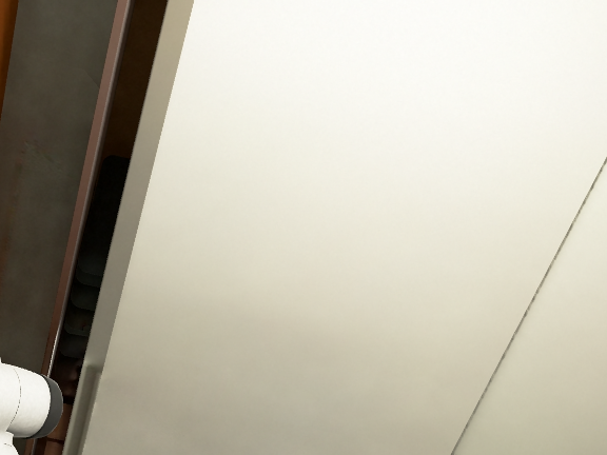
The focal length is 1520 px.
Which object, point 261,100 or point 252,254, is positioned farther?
point 252,254

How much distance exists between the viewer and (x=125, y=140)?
353.3cm

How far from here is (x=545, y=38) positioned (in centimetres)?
262.5

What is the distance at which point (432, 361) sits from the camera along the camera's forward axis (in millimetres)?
3201

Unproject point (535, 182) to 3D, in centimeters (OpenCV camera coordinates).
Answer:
(43.4, -8.4, 284.7)

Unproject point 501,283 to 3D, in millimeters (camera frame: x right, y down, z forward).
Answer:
(393, 112, 3032)

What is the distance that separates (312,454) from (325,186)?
0.807 meters

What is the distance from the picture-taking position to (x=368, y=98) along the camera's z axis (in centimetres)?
273.8

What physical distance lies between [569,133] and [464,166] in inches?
8.06

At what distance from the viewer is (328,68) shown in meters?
2.700

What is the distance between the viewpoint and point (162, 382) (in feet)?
10.846

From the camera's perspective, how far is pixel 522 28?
2615 mm

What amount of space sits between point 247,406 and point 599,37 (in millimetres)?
1199

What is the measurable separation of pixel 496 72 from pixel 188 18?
0.550 m

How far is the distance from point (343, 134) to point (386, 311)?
471 mm

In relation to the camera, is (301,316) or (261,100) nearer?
(261,100)

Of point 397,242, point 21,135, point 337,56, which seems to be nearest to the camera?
point 337,56

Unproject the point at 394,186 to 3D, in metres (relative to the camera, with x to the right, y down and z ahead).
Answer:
(0.172, -0.077, 2.878)

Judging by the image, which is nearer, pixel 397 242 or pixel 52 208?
pixel 397 242

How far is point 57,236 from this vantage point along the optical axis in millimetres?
3819

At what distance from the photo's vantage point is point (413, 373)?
3230 millimetres

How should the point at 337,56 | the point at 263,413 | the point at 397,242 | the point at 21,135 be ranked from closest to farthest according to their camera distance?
the point at 337,56 < the point at 397,242 < the point at 263,413 < the point at 21,135

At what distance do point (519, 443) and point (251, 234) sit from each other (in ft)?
2.795
